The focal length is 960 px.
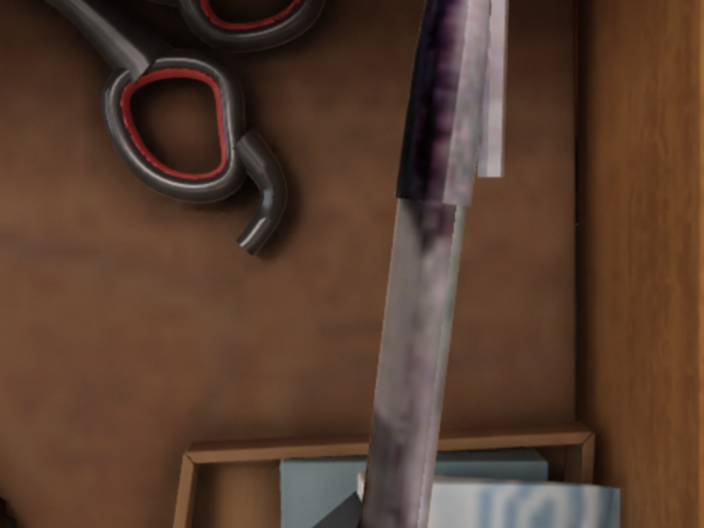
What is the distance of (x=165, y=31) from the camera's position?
23.5 centimetres

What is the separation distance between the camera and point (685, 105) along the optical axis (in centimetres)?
17.7

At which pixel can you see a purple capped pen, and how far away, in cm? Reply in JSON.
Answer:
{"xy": [393, 477], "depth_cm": 11.2}

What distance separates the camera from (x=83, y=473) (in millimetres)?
237

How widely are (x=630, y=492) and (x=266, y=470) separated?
8.6 centimetres

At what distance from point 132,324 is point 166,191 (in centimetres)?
3.5

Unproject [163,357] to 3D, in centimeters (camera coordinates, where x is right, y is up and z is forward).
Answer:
(-4.7, -2.3, 23.7)

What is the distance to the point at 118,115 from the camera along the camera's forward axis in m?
0.226

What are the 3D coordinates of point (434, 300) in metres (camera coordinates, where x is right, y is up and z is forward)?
(0.010, -0.004, 0.111)

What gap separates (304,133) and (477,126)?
0.423ft

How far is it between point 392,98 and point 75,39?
79 millimetres

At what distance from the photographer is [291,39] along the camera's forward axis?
230 mm

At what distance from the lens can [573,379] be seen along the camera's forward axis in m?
0.241

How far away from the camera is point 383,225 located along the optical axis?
0.782 ft

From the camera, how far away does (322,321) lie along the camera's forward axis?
0.782 feet
